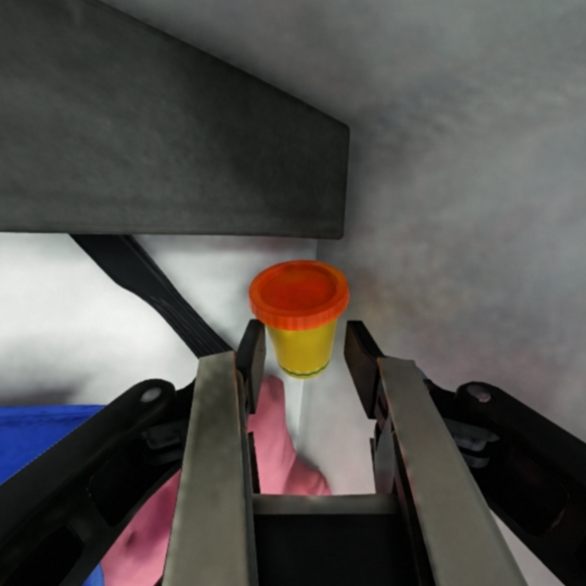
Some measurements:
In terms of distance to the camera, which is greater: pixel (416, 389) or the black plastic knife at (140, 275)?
The black plastic knife at (140, 275)
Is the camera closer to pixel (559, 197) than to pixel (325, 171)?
Yes
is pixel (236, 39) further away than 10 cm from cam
No
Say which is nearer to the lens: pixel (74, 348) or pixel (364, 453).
Pixel (74, 348)
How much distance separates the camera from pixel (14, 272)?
7.5 cm
